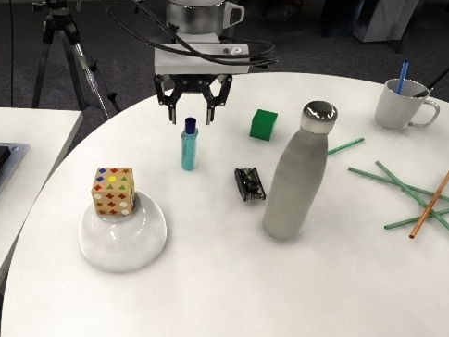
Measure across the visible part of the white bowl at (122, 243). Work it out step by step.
Actual size ≈ 14.4 cm
Edge pixels: (79, 243), (164, 221)
Size in pixels = √((164 − 79)² + (243 − 221)²) = 88 px
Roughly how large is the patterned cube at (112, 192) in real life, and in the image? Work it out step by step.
Actual size ≈ 7.4 cm
Edge pixels: (112, 167), (112, 215)
Size in pixels = 215 − 167 = 48 px
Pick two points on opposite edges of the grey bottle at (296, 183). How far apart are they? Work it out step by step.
Actual size ≈ 6.9 cm
Edge pixels: (273, 176), (318, 191)
Size in pixels = √((318 − 273)² + (191 − 176)²) = 47 px
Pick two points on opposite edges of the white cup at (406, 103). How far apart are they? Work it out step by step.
Actual size ≈ 11.0 cm
Edge pixels: (406, 79), (406, 124)
Size in pixels = 124 − 79 = 45 px
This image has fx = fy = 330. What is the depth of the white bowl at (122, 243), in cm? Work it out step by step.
Depth = focal length × actual size / size in pixels = 330 × 14.4 / 88 = 54.0 cm
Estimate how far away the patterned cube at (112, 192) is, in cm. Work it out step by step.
Depth = focal length × actual size / size in pixels = 330 × 7.4 / 48 = 50.9 cm
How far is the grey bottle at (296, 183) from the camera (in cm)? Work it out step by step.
Depth = focal length × actual size / size in pixels = 330 × 6.9 / 47 = 48.4 cm
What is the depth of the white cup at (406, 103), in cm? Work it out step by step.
Depth = focal length × actual size / size in pixels = 330 × 11.0 / 45 = 80.7 cm
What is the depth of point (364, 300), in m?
0.499
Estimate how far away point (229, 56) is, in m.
0.432
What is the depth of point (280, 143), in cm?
77.1
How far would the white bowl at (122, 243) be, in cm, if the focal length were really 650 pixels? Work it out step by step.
Depth = focal length × actual size / size in pixels = 650 × 14.4 / 88 = 106.4 cm
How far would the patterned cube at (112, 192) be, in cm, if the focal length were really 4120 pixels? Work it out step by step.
Depth = focal length × actual size / size in pixels = 4120 × 7.4 / 48 = 635.2 cm
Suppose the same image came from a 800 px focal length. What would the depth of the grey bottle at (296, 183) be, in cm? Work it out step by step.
Depth = focal length × actual size / size in pixels = 800 × 6.9 / 47 = 117.4 cm
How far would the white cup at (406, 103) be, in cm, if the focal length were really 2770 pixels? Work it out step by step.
Depth = focal length × actual size / size in pixels = 2770 × 11.0 / 45 = 677.1 cm
